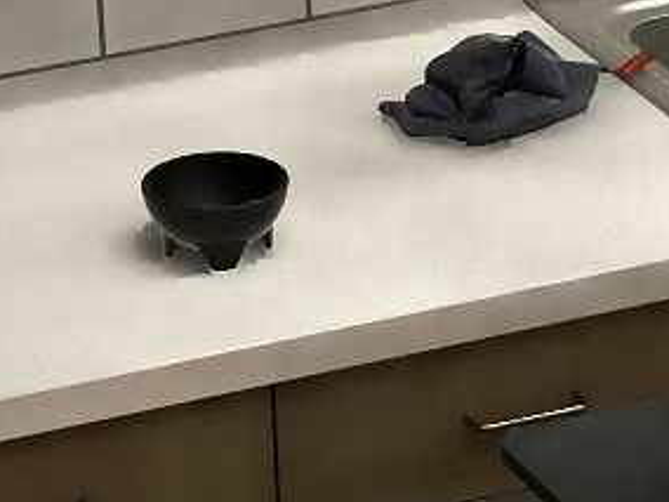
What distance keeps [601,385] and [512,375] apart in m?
0.085

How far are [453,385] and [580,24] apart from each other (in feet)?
1.888

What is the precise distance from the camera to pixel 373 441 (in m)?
4.080

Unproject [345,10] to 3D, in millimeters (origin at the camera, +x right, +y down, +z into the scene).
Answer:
(10, -221, 4610)

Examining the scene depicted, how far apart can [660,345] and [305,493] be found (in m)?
0.329

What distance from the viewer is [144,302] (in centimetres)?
404.7

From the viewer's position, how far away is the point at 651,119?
4.359 m

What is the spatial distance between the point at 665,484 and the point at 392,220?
1.541 ft

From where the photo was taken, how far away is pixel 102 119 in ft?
14.451

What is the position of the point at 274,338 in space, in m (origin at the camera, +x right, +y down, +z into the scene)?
(-0.048, 0.069, 3.977)

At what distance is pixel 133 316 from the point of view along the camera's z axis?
4.023 meters

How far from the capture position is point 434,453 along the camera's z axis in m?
4.107

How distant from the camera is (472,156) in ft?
14.099

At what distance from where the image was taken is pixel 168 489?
401.9 centimetres

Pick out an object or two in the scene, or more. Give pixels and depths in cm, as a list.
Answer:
- dark cloth (524,93): 432.8 cm
- black bowl (227,213): 406.0 cm
